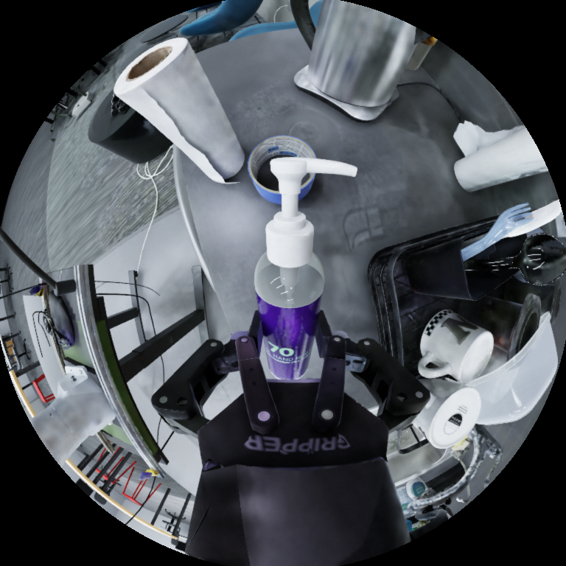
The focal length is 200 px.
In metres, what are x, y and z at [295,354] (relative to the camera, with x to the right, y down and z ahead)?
(0.010, 0.060, 0.158)

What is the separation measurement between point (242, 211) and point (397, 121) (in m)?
0.33

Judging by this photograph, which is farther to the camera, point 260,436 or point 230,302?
point 230,302

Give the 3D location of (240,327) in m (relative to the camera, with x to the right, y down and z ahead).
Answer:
(-0.063, 0.067, 0.288)

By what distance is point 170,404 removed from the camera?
0.07 metres

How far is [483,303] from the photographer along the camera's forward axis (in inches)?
7.02

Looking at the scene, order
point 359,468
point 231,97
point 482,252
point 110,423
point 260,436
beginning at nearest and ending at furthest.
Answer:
point 359,468, point 260,436, point 482,252, point 231,97, point 110,423

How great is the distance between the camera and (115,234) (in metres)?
1.15

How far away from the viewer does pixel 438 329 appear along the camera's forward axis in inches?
8.02

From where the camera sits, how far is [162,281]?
1.18 meters

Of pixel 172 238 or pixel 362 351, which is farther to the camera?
pixel 172 238

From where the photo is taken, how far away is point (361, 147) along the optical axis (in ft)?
0.80

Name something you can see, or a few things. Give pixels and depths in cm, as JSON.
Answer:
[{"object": "paper towel roll", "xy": [472, 167], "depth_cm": 18.7}, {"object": "white mug", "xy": [449, 331], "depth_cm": 18.7}, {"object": "white paper roll", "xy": [177, 115], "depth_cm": 10.3}, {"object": "purple bottle", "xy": [292, 293], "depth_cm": 11.0}, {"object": "cutlery holder", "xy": [444, 267], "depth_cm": 14.0}]

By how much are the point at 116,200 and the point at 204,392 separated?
1.80m

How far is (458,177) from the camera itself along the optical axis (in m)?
0.23

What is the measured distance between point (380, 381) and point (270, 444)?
0.233 feet

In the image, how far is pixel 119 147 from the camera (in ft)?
2.44

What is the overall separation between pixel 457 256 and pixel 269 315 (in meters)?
0.16
